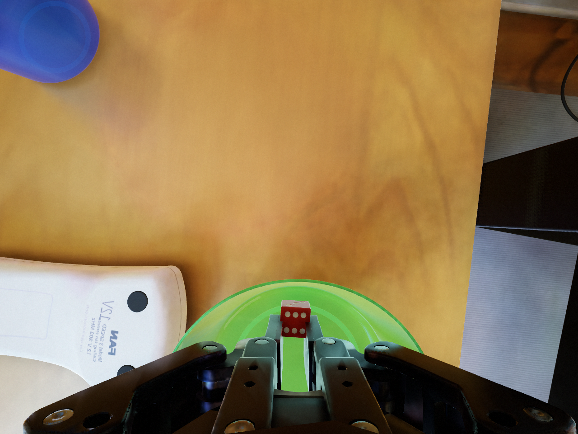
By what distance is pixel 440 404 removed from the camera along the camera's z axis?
0.320 ft

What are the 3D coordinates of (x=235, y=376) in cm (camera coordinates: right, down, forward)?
(-1.5, 4.3, 8.7)

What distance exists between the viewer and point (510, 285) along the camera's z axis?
0.936 meters

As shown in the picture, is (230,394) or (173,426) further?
(173,426)

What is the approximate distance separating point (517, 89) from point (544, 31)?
0.624ft

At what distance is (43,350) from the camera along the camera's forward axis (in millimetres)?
156

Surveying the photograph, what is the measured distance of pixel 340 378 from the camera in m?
0.086

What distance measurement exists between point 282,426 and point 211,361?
0.042m

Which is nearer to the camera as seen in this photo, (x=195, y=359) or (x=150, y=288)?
(x=195, y=359)

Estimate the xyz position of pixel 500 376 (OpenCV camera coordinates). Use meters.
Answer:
(0.618, 0.466, 0.935)

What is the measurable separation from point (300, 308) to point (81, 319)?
0.101 metres

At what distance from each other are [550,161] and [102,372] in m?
0.474

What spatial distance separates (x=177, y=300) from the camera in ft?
0.511

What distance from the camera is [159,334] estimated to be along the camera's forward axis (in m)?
0.145

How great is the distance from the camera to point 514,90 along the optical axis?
3.082ft

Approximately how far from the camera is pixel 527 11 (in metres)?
0.935

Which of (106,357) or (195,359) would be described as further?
(106,357)
